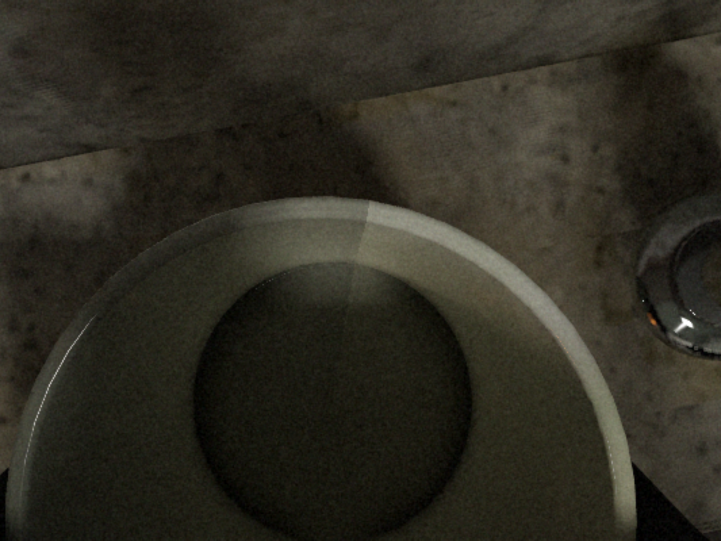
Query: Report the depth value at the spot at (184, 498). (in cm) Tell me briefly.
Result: Depth: 13.9 centimetres.
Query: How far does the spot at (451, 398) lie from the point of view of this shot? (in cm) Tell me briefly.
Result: Estimated at 16.8 centimetres.
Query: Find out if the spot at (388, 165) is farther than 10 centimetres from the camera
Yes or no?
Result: yes
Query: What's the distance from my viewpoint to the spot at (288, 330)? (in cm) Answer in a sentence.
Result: It's about 16.8 centimetres away.
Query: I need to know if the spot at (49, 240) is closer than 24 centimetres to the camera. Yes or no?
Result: yes
